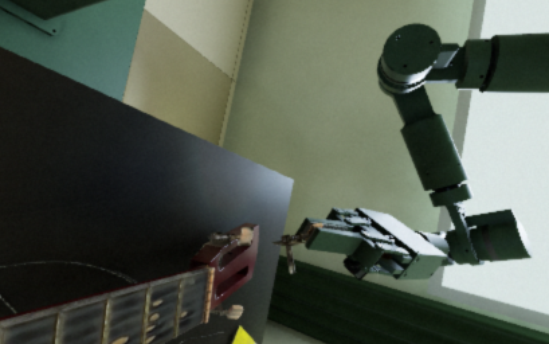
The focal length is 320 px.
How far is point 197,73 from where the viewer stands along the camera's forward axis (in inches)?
55.51

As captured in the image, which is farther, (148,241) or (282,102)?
(282,102)

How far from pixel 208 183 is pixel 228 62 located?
4.391ft

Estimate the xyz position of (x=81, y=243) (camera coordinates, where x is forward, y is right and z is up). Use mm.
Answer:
(253, -170, -63)

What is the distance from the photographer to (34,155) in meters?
0.213

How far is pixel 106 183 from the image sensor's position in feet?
0.886

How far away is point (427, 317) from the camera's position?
109.7 cm

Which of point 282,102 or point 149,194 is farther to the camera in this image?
point 282,102

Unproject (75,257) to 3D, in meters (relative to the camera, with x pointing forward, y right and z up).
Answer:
(0.250, -0.173, -0.074)

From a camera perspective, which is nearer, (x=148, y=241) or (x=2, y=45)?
(x=148, y=241)

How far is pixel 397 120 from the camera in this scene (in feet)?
4.291

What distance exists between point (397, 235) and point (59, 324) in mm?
370

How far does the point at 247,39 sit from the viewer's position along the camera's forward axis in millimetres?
1703

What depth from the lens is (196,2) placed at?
4.439 feet

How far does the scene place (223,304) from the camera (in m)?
0.470

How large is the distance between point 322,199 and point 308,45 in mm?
729

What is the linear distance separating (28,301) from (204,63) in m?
1.371

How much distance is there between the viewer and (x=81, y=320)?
0.162m

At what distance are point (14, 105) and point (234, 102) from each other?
1.497 meters

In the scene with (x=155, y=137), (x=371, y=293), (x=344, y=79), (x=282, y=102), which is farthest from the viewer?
(x=282, y=102)

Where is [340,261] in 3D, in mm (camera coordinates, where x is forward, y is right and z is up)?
(1288, 241, -349)

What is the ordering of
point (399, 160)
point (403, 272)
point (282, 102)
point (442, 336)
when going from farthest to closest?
point (282, 102) → point (399, 160) → point (442, 336) → point (403, 272)

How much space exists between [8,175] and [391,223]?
17.09 inches
